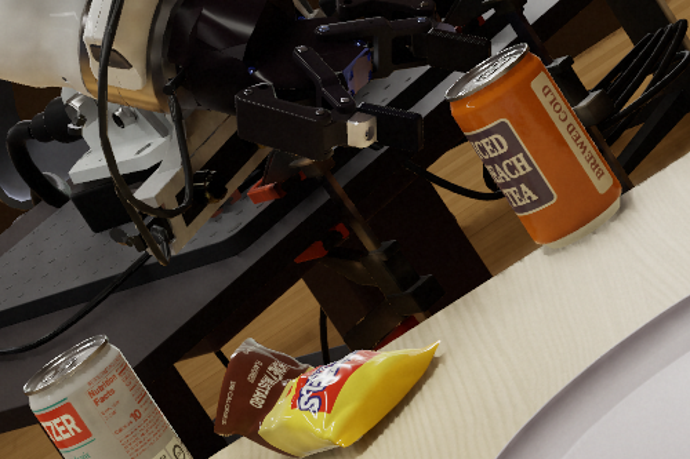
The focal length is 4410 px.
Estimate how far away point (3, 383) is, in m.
2.887
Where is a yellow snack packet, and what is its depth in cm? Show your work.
Pixel: (349, 405)
Opposite edges: (219, 397), (399, 400)
Size in the image = sqrt((399 - 219)^2 + (400 - 397)^2) = 180 px
True size: about 9.8 cm
Distance = focal length * true size / size in the image = 4410 * 9.8 / 180 = 240.1 cm
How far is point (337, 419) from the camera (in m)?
2.316
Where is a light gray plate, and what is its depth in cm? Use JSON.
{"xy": [625, 423], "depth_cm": 206.4}
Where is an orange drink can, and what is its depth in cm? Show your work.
Pixel: (511, 142)
Opposite edges: (480, 63), (590, 232)
Size in the image = sqrt((590 - 480)^2 + (232 - 63)^2) = 202 px
True size: about 11.6 cm
Distance = focal length * true size / size in the image = 4410 * 11.6 / 202 = 253.2 cm
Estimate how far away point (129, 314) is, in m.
2.846
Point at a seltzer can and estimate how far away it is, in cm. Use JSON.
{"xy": [93, 376], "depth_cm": 237.5}
